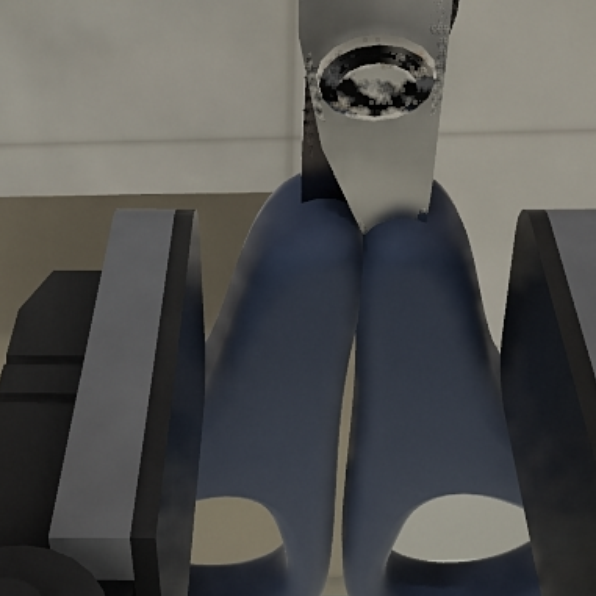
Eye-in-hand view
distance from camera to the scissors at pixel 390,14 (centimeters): 8.3
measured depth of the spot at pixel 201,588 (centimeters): 18.3
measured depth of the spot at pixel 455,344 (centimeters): 11.5
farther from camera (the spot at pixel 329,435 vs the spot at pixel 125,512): spot at pixel 329,435
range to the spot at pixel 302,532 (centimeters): 15.2
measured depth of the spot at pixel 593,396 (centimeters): 9.0
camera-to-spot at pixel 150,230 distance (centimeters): 10.4
